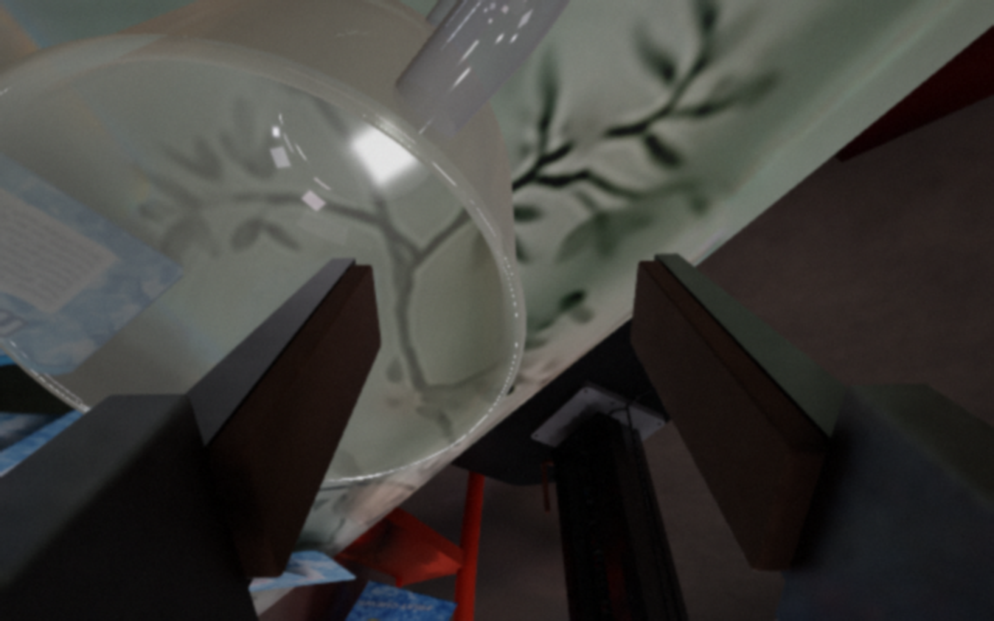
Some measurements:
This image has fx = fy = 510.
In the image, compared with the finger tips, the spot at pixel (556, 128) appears higher.
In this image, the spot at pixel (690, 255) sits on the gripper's right.
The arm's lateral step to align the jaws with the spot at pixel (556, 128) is 1.8 cm to the right.
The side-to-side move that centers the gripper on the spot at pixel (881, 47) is 10.7 cm to the right.
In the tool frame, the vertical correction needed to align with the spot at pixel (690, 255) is 2.4 cm down.
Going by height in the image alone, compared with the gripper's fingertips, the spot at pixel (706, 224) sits higher.
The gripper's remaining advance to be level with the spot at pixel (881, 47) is 8.0 cm.
